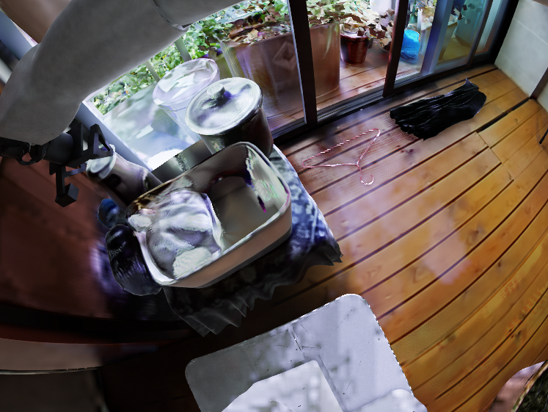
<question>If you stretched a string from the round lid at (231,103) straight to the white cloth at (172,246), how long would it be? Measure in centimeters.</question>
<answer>31.7 cm</answer>
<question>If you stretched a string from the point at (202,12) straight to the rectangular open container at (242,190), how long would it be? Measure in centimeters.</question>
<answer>49.2 cm</answer>
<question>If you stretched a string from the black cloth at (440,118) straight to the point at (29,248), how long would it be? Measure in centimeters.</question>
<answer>143.2 cm</answer>
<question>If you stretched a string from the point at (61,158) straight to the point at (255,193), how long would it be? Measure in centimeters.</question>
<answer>44.1 cm</answer>
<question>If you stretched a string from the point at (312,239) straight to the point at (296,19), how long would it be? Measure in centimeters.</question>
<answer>60.7 cm</answer>
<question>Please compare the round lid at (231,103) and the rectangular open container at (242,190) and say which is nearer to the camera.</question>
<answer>the round lid</answer>
